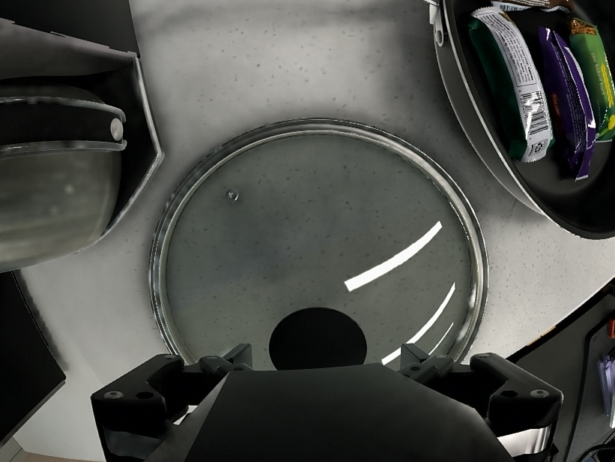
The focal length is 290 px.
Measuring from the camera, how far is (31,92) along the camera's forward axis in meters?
0.112

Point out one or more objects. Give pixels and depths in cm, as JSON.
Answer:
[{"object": "purple wrapped snack bar", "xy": [568, 118], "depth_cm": 16.3}]

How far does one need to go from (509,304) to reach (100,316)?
39.8cm

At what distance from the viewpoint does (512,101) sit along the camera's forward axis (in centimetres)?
16.5

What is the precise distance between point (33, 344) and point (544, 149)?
55.2cm

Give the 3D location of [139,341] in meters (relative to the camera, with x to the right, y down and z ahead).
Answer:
(-0.166, 0.107, 0.243)

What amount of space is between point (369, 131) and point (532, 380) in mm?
170

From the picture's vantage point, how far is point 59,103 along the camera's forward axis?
8.3 centimetres

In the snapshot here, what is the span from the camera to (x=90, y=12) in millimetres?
122

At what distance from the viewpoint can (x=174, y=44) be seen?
19.1cm

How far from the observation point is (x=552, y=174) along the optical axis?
0.627 ft

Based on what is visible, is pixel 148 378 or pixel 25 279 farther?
pixel 25 279

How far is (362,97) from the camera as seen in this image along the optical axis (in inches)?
7.64

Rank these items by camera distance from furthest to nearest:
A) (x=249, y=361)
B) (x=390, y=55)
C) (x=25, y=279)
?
(x=25, y=279), (x=390, y=55), (x=249, y=361)

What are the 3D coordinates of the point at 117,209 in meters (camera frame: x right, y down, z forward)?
(-0.157, -0.018, 0.207)

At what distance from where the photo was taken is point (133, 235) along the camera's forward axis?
22.2 centimetres

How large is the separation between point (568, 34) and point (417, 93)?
20.3 centimetres
